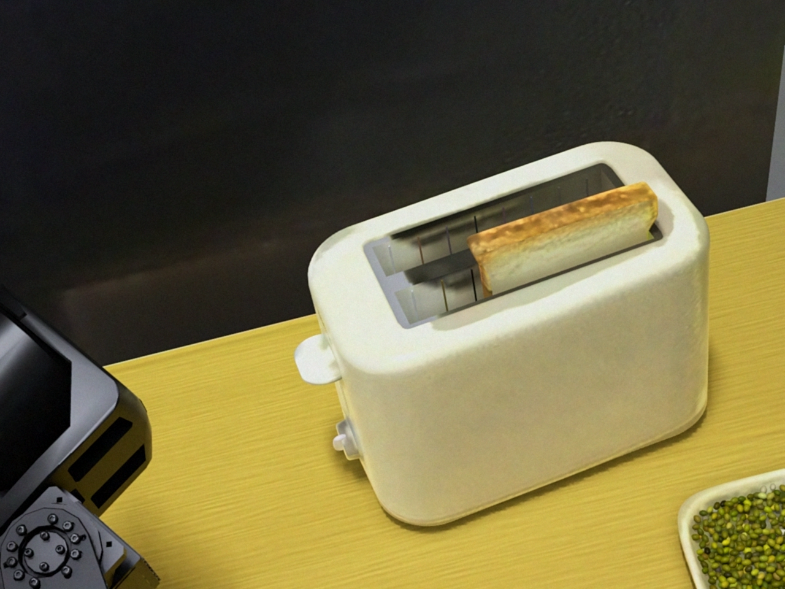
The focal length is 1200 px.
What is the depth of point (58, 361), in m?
0.52
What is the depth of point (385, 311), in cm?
68.6
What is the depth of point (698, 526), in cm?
73.2
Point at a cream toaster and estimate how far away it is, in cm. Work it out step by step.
Position in the image: (513, 424)
Edges: (339, 397), (710, 255)
Size in pixels = √((710 − 339)² + (397 − 255)²) = 397 px
Actual size ≈ 22.9 cm
Distance from the camera = focal length × actual size / size in pixels = 1200 × 22.9 / 397 = 69.2 cm
